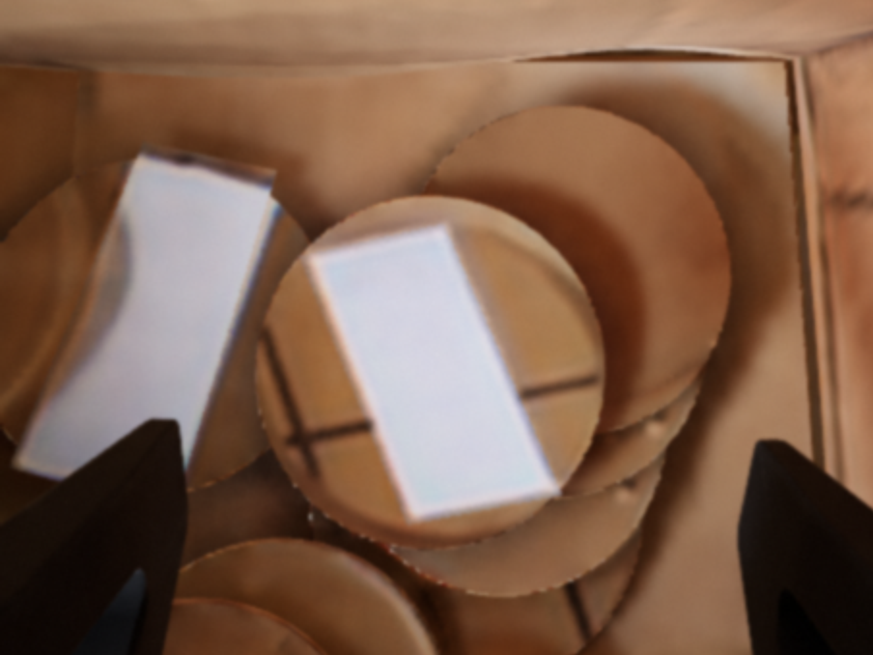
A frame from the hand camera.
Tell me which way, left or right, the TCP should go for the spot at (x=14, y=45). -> Left
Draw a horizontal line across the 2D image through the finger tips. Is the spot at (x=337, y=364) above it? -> Yes
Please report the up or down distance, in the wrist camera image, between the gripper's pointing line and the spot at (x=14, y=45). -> 27 mm up
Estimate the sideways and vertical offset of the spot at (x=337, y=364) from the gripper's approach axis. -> 19 mm to the left, 15 mm down
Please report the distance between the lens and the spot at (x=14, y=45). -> ~150 mm
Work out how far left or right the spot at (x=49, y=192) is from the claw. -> 66 mm to the left
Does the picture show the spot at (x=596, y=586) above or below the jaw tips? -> Below
